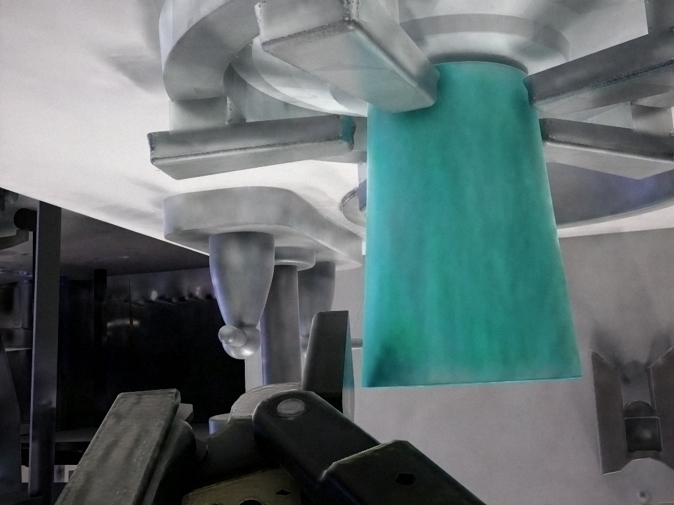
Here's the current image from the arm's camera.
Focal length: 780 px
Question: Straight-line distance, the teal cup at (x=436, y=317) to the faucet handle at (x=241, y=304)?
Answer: approximately 18.3 centimetres

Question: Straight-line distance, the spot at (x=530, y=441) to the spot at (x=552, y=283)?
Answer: approximately 32.7 centimetres

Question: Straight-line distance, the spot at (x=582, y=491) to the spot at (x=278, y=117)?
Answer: approximately 33.4 centimetres

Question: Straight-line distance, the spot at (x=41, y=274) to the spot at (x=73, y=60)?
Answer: approximately 136.8 centimetres

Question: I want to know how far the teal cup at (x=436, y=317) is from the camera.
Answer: approximately 15.4 centimetres

